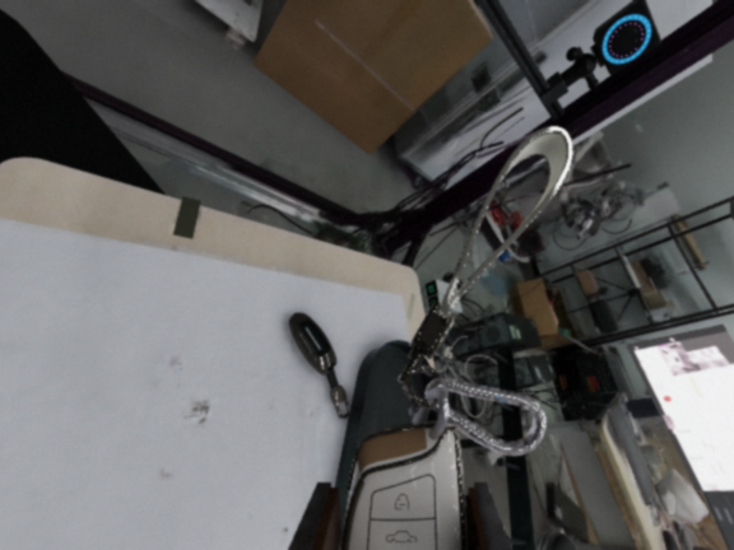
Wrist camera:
Give me the direct distance from the white key fob at (413,483) to the dark key fob at (305,331). Round it.
=> 1 foot
Is the surface at (203,23) nearer the camera than the white key fob at (413,483), or is it the reverse?
=> the white key fob at (413,483)
Need the farther of the dark key fob at (305,331) and the surface at (422,159) from the camera.
=> the surface at (422,159)
Give me the depth of the surface at (574,55). Round it.
=> 3 feet
i need the depth for the surface at (444,213)
Round it.
=> 5 feet
